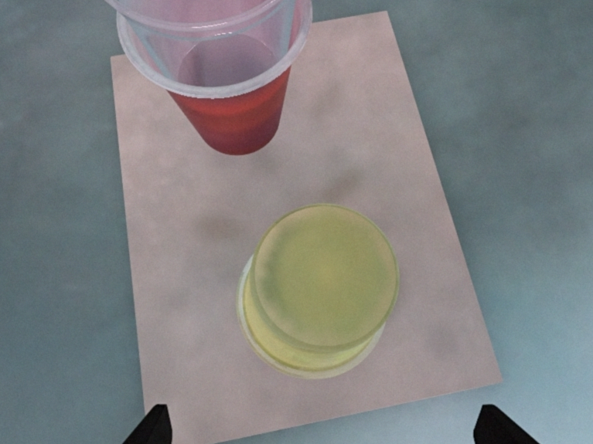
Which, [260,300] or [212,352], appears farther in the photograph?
[212,352]

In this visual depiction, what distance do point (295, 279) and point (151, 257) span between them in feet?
0.370

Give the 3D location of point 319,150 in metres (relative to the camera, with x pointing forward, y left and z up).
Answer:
(0.235, -0.013, 0.040)

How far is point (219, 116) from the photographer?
179 millimetres

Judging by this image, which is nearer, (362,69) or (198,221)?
(198,221)

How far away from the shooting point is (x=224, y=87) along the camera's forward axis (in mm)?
151

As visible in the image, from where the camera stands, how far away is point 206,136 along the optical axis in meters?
0.210

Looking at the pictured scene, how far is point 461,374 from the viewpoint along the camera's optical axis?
0.203 m

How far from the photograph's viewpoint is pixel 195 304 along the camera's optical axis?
21.0cm

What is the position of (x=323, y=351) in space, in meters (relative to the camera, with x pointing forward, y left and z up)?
(0.128, -0.008, -0.040)

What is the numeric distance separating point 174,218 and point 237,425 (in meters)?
0.107

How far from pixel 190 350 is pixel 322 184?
10.9 cm

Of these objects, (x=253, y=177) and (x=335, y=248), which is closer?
(x=335, y=248)

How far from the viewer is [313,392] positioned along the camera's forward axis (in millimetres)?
199

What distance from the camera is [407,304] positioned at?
21.2 cm

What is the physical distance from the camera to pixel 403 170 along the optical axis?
232mm

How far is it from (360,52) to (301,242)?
0.536 ft
